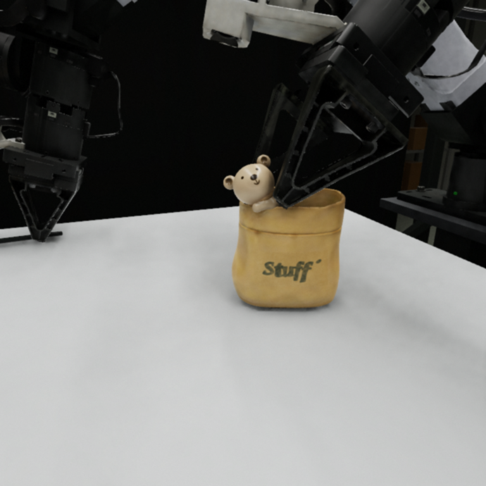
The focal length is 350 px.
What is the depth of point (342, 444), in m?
0.150
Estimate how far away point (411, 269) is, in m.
0.313
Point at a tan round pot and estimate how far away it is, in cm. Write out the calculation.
Position in the image: (295, 241)
Edges: (238, 231), (341, 231)
Size in the image = 341 - 238 = 103 px
Actual size ≈ 7.0 cm
Distance = focal length · actual size / size in the image = 350 · 7.0 / 103 = 23.8 cm
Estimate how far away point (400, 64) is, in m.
0.220
